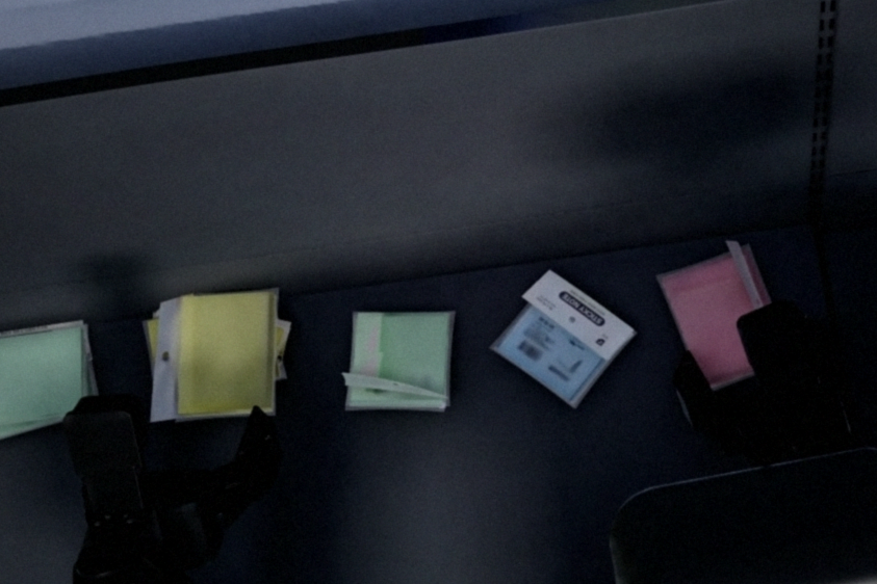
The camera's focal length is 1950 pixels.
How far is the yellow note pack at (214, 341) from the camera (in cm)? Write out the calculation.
Real size: about 10.7 cm
Opposite edges: (212, 417), (216, 293)
Size in the image = sqrt((216 - 212)^2 + (417 - 293)^2) = 124 px
Distance from the camera = focal length * real size / size in the image = 1950 * 10.7 / 124 = 168.3 cm
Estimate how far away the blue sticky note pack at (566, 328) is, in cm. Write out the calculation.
Real size: about 8.2 cm
Opposite edges: (532, 377), (589, 297)
Size in the image = sqrt((589 - 532)^2 + (377 - 297)^2) = 98 px
Distance from the camera = focal length * real size / size in the image = 1950 * 8.2 / 98 = 163.2 cm
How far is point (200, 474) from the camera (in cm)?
138.4
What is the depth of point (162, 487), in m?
1.374
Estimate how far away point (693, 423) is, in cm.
151.9
